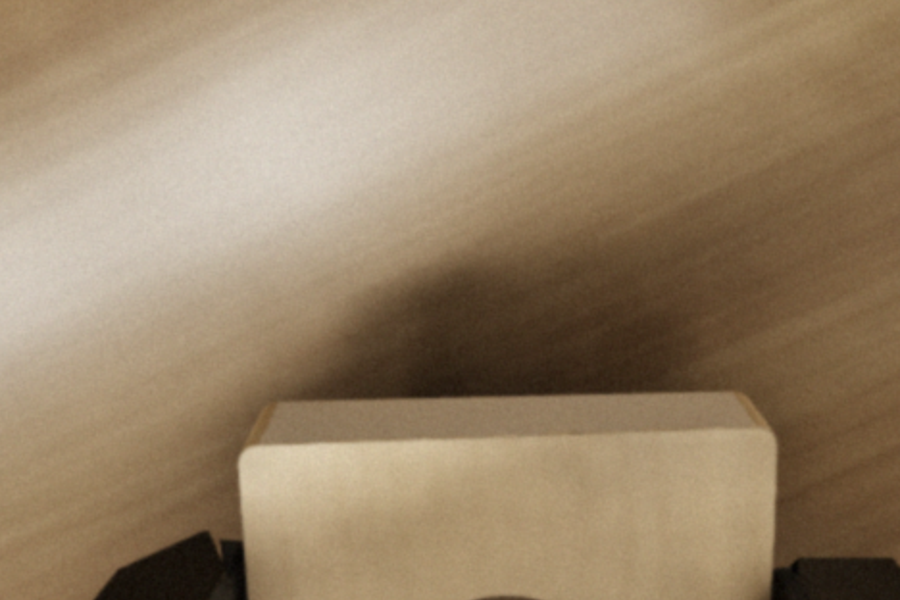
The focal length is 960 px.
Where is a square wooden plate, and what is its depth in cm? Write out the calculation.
Position in the image: (360, 504)
Opposite edges: (244, 551), (772, 551)
Apparent span = 772 - 244 = 528 px
Real span ≈ 4.3 cm
Distance from the camera = focal length · real span / apparent span = 960 · 4.3 / 528 = 7.8 cm
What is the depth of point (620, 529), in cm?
7.7
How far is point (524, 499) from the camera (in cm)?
7.7
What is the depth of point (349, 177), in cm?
10.3
